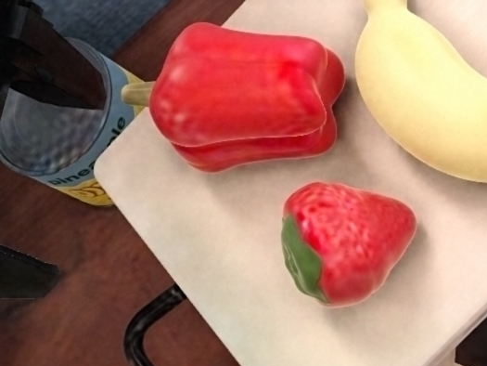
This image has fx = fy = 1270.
Prompt: Length of the red bell pepper?
a. 2.9 inches b. 0.8 inches c. 1.5 inches d. 0.4 inches
Response: a

Prompt: Could you tell me the width of the red bell pepper?
a. 1.9 inches b. 0.9 inches c. 0.4 inches d. 0.2 inches
Response: a

Prompt: Estimate the real-world distance between the red strawberry at column 338, row 232 and the red bell pepper at column 256, row 117.
a. 12.9 inches b. 3.8 inches c. 7.0 inches d. 2.1 inches
Response: d

